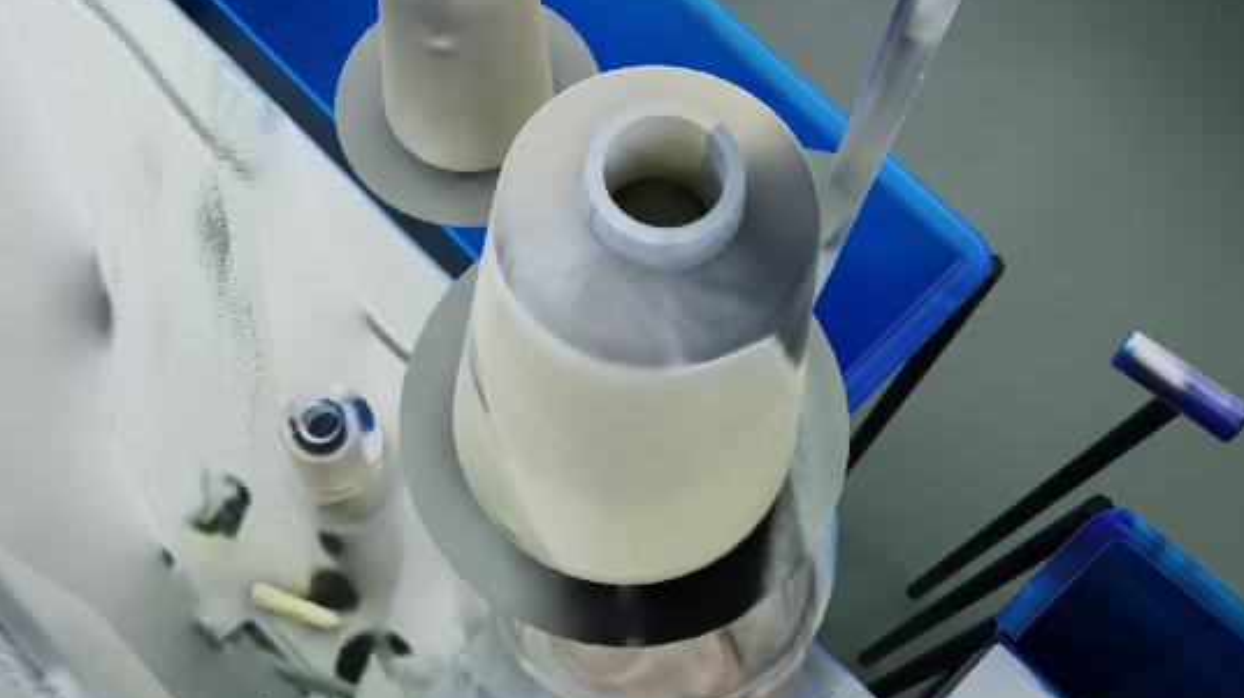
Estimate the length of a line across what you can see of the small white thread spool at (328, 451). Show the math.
True span ≈ 5.3 cm
Endpoints: (290, 471), (380, 426)
Span in the image = √((380 − 290)² + (471 − 426)²) = 101 px
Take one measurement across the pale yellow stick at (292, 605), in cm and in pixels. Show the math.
True span ≈ 5.2 cm
Endpoints: (253, 590), (338, 624)
Span in the image = √((338 − 253)² + (624 − 590)²) = 92 px
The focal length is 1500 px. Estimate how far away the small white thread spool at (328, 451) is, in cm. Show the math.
Distance from the camera = focal length × true span / span in the image = 1500 × 5.3 / 101 = 78.7 cm
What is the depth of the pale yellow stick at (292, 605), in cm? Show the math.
Distance from the camera = focal length × true span / span in the image = 1500 × 5.2 / 92 = 84.8 cm
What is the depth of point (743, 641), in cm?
80.7
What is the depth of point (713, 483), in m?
0.479
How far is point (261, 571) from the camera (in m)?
0.859
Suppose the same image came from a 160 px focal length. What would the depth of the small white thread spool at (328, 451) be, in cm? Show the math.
Distance from the camera = focal length × true span / span in the image = 160 × 5.3 / 101 = 8.4 cm
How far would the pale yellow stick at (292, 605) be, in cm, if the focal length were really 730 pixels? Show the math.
Distance from the camera = focal length × true span / span in the image = 730 × 5.2 / 92 = 41.3 cm
